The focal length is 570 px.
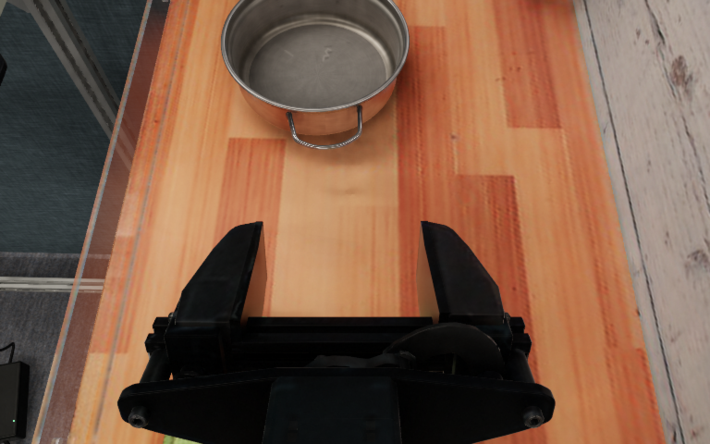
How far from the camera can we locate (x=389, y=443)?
11.4 centimetres

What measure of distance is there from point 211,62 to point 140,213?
0.103m

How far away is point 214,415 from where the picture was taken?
13.6cm

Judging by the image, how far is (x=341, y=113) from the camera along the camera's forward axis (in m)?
0.291

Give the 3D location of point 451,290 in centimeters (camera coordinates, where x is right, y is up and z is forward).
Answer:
(2.6, -1.8, 15.2)

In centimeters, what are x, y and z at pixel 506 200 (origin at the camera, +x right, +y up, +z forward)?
(7.8, 1.1, 29.4)

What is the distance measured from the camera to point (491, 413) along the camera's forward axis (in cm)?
13.5

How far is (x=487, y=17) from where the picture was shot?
354 millimetres

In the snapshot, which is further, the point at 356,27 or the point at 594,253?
the point at 356,27

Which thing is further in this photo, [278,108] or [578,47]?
[578,47]

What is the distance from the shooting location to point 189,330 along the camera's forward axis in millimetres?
143

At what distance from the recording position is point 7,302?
97.0 centimetres

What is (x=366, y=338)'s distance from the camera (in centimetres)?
14.9

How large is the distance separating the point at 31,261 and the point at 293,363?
1.018 meters

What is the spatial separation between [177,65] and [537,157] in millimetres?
210

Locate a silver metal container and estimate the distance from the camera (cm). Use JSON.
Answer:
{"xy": [364, 53], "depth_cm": 33.6}

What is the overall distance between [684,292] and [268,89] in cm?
22.9

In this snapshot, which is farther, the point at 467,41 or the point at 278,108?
the point at 467,41
